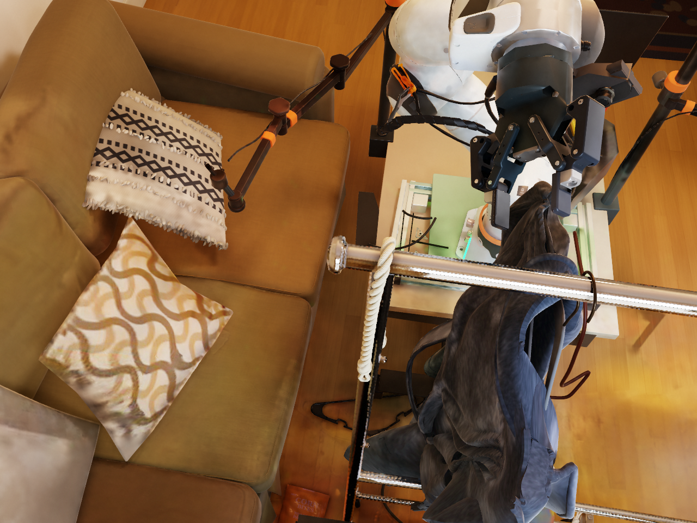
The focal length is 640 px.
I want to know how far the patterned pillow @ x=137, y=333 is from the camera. 5.2 feet.
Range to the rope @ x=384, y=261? 1.8 feet.
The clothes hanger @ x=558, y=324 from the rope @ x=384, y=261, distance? 0.7 feet.
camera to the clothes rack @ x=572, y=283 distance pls 1.8 feet.
